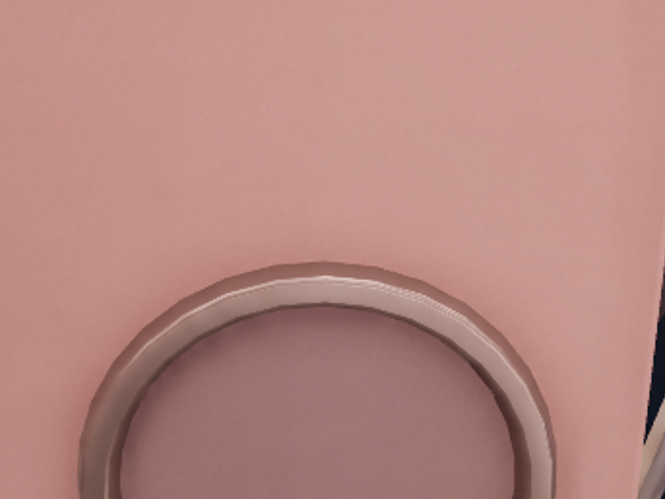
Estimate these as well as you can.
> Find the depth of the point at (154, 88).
1.7 inches
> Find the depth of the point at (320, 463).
2.0 inches
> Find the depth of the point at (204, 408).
1.9 inches
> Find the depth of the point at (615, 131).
1.8 inches
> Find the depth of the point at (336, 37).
1.7 inches
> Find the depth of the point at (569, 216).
1.8 inches
